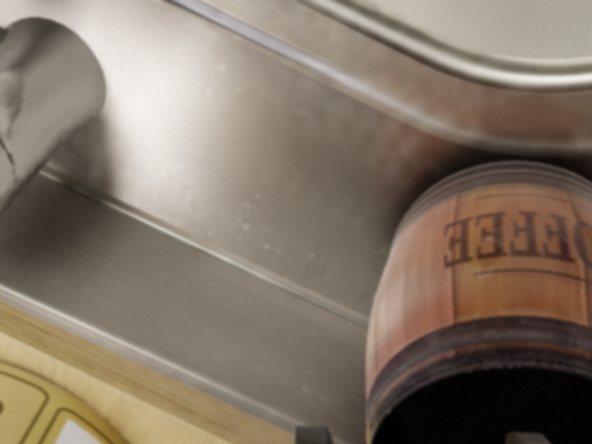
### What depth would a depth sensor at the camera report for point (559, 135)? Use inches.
~10.7 inches

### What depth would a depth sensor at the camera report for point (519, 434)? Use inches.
~6.3 inches

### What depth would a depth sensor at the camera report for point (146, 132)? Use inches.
~11.9 inches

